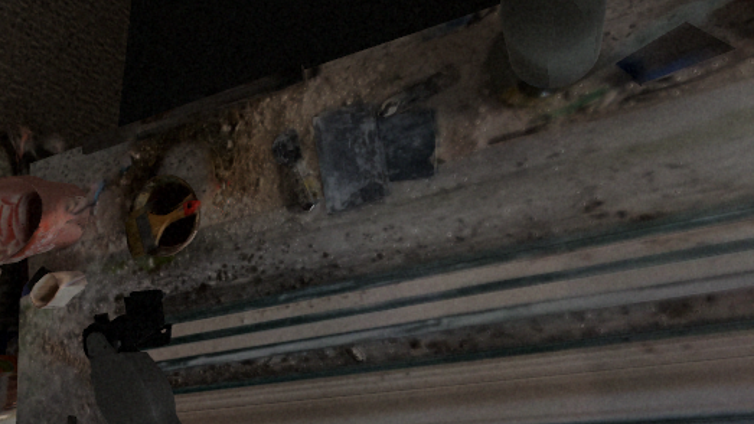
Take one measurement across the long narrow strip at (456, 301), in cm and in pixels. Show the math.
Actual size ≈ 12.5 cm
Endpoints: (449, 264), (461, 328)
Size in the image = √((461 − 449)² + (328 − 264)²) = 65 px
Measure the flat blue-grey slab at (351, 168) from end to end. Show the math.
Actual size ≈ 20.3 cm
Endpoints: (342, 114), (357, 204)
Size in the image = √((357 − 342)² + (204 − 114)²) = 91 px
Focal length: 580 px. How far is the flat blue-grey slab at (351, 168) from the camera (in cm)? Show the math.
Distance = focal length × actual size / size in the image = 580 × 20.3 / 91 = 129.4 cm
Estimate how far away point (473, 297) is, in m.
1.097
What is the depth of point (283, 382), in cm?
123.3
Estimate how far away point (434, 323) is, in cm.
112.4
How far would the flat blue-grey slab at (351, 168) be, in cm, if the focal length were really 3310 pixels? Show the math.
Distance = focal length × actual size / size in the image = 3310 × 20.3 / 91 = 738.4 cm
